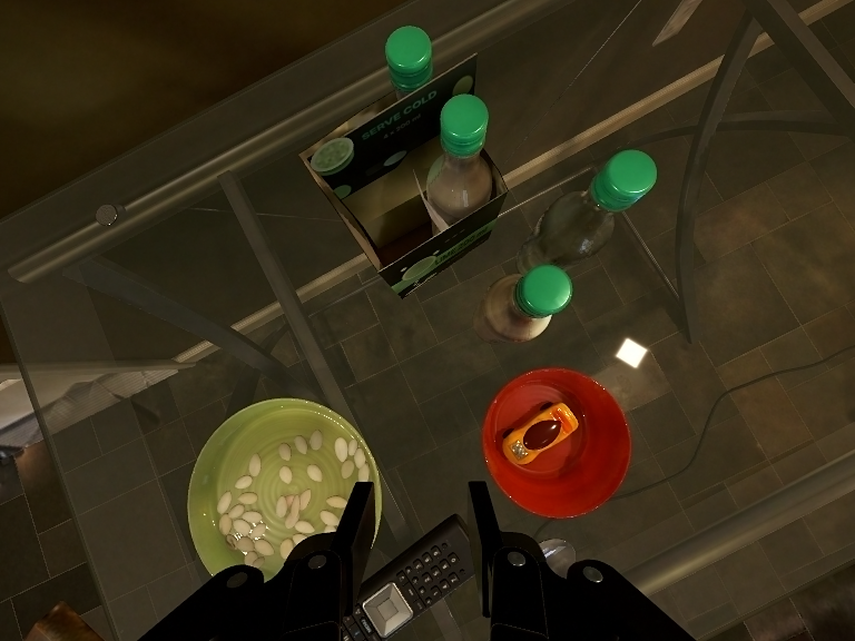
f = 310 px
Which horizontal and vertical shift centers the end effector on the bottle at (493, 311)?
a) right: 4.7cm and down: 7.9cm
b) left: 4.7cm and down: 7.9cm
c) right: 4.7cm and up: 7.9cm
d) left: 4.7cm and up: 7.9cm
c
Should the hand be moved left or right to match up with the green plate at (295, 415)?
a) left
b) right
a
Does the TCP fall short of the green plate at (295, 415) after 9cm along its heading?
a) Yes
b) No
a
Distance the end effector must still advance to draw even with the bottle at (493, 311)?
a) 2.0cm
b) 5.2cm
c) 8.4cm
d) 3.2cm
c
How far is the surface at (561, 462) from the end effector fingertips?
a) 14.6cm
b) 9.6cm
c) 22.1cm
c
Operator question: how far should I jog the arm left/right and up/down to center on the surface at (468, 137)?
a) right: 2.4cm and up: 17.0cm
b) left: 2.4cm and down: 17.0cm
c) left: 2.4cm and up: 17.0cm
d) right: 2.4cm and down: 17.0cm
a
how far left or right do the fingers have to go to be in line with the surface at (395, 595)
a) right: 2.5cm
b) left: 2.5cm
b
Looking through the gripper camera, what's the vertical distance between the gripper's aim line and the surface at (395, 595)?
a) up: 17.0cm
b) down: 17.0cm
b
